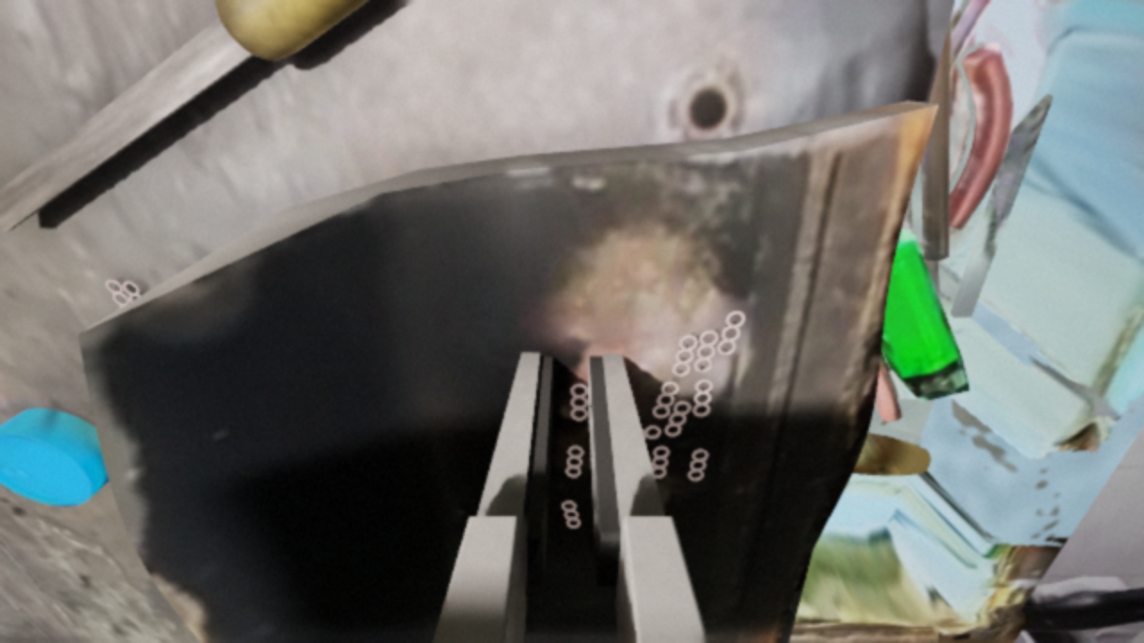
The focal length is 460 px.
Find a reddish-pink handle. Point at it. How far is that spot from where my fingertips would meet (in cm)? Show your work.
Where the fingertips would meet: at (571, 377), depth ≈ 10.6 cm
Reddish-pink handle: at (966, 200), depth ≈ 16.6 cm
Forward = object depth − fingertip depth = 16.6 − 10.6 = 6.0 cm
Right of the fingertips ≈ 14.1 cm
Down from the fingertips ≈ -5.6 cm
Total distance = √(forward² + right² + down²) = √(6.0² + 14.1² + (-5.6)²) = 16.3 cm
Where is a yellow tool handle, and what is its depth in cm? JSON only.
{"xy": [265, 29], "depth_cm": 7.7}
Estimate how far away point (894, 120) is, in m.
0.082
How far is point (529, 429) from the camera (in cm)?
8.1
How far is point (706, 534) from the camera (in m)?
0.133
